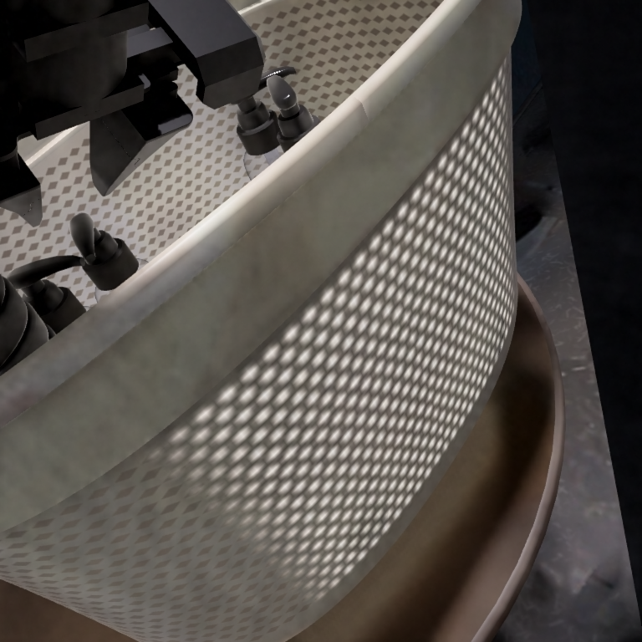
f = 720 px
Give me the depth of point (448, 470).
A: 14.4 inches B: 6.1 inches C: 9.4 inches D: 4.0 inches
A: 14.4 inches
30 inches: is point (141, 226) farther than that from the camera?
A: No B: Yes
A: No
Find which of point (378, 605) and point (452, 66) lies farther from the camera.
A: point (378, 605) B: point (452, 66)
A: point (378, 605)
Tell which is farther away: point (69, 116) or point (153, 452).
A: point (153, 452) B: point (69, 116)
B: point (69, 116)
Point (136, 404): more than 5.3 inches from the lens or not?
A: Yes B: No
A: Yes
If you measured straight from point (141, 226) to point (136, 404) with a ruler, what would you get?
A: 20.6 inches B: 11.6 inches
B: 11.6 inches
